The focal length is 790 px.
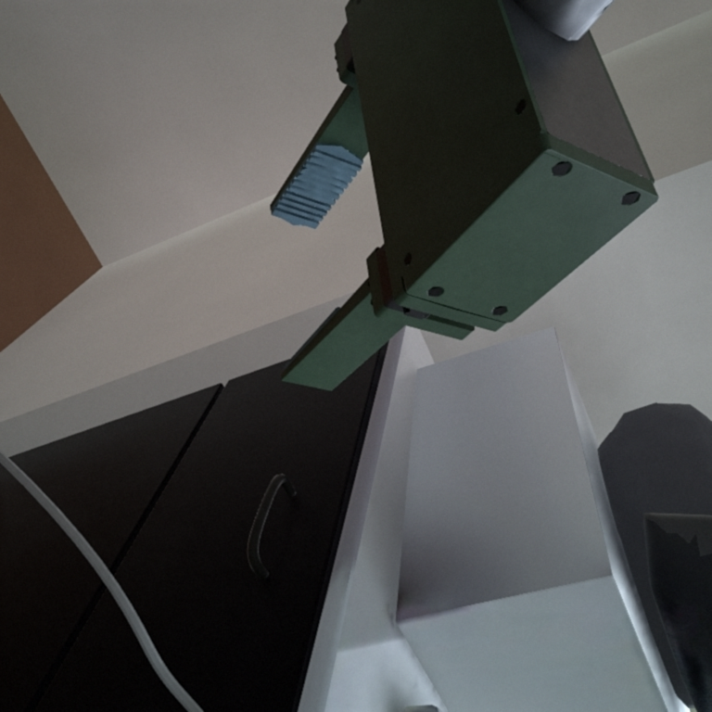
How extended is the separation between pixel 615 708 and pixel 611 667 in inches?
1.48

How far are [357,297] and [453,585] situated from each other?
0.253 meters

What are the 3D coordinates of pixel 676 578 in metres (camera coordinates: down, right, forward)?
(0.131, 0.188, 0.463)

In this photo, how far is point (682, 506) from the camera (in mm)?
547

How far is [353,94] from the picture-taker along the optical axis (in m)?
0.327

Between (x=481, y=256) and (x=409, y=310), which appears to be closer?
(x=481, y=256)

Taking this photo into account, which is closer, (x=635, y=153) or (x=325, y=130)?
(x=635, y=153)

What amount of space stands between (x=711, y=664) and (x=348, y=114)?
37.9 cm

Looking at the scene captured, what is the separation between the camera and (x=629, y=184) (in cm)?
21.0

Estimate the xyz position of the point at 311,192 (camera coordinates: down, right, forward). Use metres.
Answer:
(-0.076, -0.021, 0.367)

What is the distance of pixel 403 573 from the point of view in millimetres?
500

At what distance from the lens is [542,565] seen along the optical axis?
1.498ft

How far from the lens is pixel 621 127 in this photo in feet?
0.745

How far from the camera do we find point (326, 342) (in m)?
0.304

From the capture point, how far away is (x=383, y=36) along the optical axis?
0.288 meters

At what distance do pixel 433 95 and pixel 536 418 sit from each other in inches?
14.55

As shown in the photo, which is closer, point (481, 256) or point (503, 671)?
point (481, 256)
